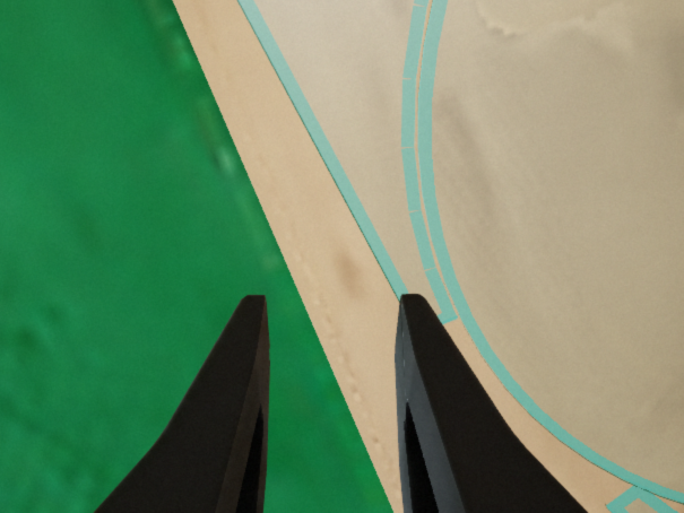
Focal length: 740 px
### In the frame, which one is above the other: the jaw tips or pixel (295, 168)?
pixel (295, 168)

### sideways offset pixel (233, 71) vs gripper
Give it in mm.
17 mm to the left

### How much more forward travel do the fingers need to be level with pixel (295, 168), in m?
about 0.036 m

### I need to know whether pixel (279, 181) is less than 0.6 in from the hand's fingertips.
no

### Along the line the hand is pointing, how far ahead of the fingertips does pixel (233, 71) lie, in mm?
about 43 mm

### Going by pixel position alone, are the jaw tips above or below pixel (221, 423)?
above

